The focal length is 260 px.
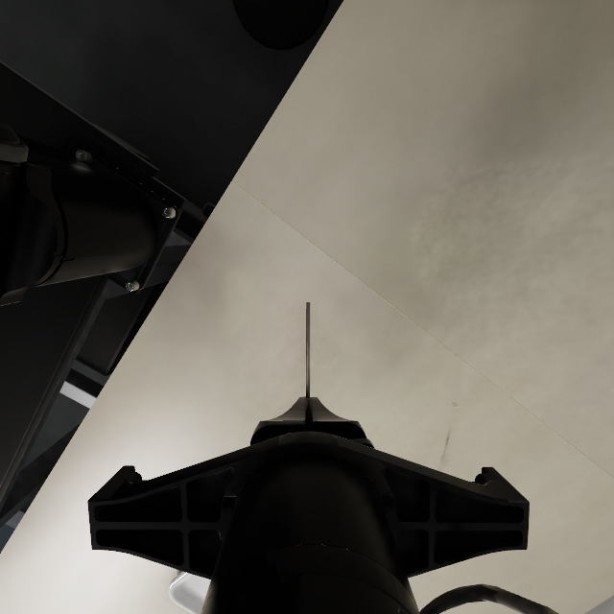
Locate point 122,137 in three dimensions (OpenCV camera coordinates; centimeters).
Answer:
(-62.9, -57.7, 89.6)

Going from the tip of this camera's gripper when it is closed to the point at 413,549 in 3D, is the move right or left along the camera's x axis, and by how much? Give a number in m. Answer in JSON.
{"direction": "right", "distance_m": 0.041}

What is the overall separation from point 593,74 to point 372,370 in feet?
1.002

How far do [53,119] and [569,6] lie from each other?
40.0 cm

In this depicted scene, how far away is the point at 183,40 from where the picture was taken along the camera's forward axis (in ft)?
2.703

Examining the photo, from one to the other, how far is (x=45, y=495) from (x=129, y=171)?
16.15 inches

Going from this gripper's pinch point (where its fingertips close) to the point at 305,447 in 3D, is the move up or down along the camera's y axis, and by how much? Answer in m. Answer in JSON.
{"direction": "up", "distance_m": 0.025}

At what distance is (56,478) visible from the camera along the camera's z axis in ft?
1.058

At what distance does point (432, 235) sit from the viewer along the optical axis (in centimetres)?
24.2

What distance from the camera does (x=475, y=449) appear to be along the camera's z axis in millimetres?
301

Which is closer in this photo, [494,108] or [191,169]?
[494,108]

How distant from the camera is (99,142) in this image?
20.3 cm

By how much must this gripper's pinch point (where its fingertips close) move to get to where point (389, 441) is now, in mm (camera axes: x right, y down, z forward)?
(93, 77, 112)

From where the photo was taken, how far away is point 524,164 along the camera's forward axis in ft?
0.741

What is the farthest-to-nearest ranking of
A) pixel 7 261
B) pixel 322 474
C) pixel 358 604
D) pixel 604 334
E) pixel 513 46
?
pixel 604 334, pixel 513 46, pixel 7 261, pixel 322 474, pixel 358 604

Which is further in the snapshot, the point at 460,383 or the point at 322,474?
the point at 460,383

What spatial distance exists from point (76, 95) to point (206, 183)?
48.7cm

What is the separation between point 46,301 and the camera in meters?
0.238

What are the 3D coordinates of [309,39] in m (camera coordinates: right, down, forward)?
(0.007, -0.830, 0.818)

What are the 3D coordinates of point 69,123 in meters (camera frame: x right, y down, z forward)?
(-0.181, -0.140, 0.201)

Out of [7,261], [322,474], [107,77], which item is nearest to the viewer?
[322,474]

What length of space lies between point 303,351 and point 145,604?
459 millimetres

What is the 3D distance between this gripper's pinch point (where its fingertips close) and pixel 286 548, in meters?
0.129

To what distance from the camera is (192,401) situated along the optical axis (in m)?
0.292

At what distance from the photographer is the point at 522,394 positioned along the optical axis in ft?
0.926

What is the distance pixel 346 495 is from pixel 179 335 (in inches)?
9.50

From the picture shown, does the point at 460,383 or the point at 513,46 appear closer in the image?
the point at 513,46
